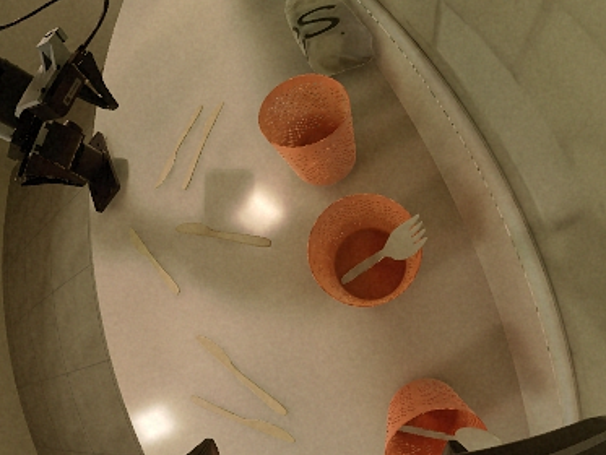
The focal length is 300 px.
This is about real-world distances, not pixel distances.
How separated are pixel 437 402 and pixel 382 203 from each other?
176 mm

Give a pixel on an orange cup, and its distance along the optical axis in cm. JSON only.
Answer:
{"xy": [317, 166], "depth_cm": 30.7}

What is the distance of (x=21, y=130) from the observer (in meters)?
0.178

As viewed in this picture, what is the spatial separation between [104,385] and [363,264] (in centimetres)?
188.1

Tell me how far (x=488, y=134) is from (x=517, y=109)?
0.058m

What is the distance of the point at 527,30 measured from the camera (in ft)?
0.375

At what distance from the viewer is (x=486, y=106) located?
0.204 m

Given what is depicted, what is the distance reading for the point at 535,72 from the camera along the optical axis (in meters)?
0.127

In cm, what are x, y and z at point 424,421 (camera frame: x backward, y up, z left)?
(-26.6, -22.0, -13.6)

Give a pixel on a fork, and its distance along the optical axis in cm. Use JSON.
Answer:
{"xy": [402, 251], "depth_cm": 23.4}

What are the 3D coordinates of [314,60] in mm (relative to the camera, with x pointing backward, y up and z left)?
(-380, 238, -11)

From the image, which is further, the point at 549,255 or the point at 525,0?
the point at 549,255

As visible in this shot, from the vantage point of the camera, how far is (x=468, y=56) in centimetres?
19.3

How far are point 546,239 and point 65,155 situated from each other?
2.095 ft

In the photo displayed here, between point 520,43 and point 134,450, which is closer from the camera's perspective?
point 520,43

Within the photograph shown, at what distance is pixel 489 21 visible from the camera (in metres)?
0.144

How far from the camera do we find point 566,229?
0.493 feet

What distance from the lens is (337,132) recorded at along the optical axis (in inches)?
10.30

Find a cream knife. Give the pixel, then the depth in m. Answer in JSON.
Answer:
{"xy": [244, 379], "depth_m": 0.334}

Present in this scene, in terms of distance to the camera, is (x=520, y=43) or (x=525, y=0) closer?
(x=525, y=0)
